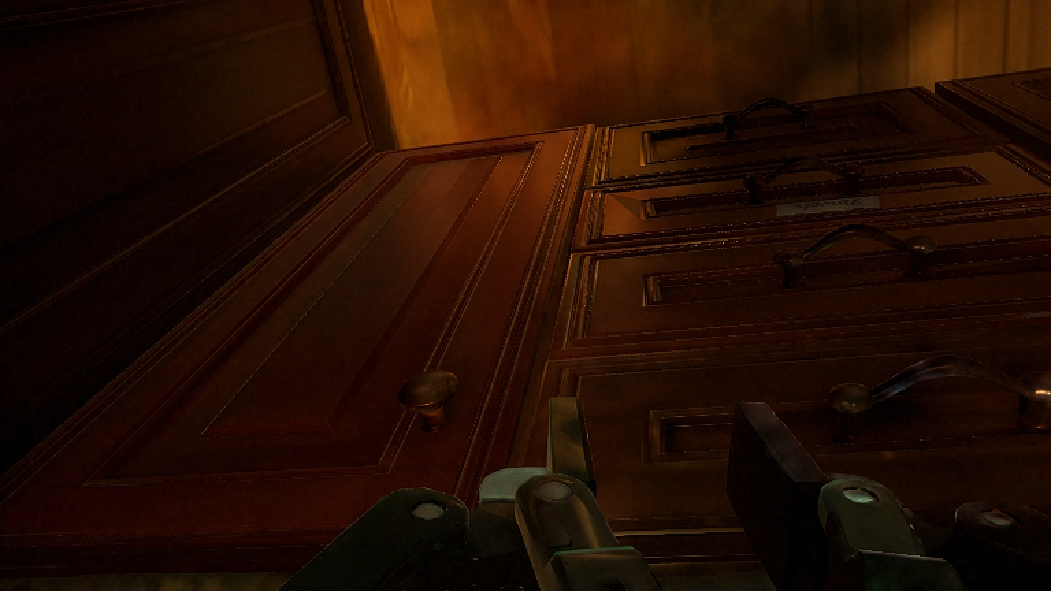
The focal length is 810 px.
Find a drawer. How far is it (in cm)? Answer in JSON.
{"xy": [736, 149], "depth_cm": 81.3}
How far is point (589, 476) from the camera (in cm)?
13.1
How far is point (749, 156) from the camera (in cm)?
76.6
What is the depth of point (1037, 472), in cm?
30.6
